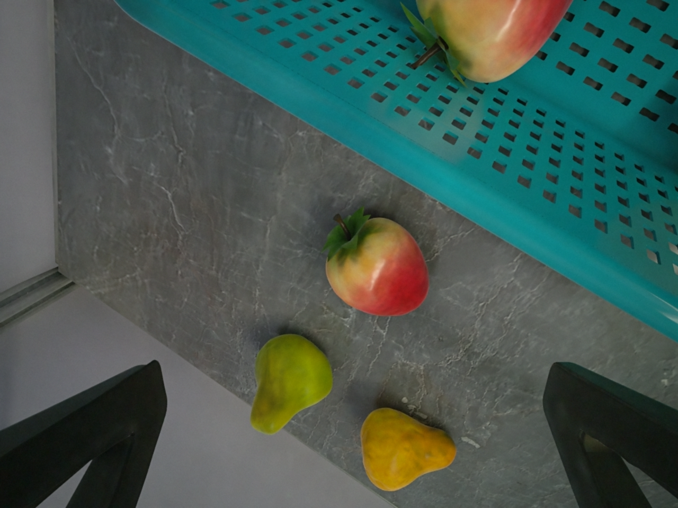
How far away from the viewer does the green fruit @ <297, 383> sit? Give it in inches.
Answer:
13 in
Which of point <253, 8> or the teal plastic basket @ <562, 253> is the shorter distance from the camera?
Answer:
The teal plastic basket @ <562, 253>
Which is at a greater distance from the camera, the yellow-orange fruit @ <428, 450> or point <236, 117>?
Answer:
The yellow-orange fruit @ <428, 450>
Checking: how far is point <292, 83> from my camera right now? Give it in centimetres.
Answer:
14 cm
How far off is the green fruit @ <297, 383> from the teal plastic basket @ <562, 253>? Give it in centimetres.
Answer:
25 cm
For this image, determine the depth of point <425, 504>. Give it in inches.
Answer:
17 in
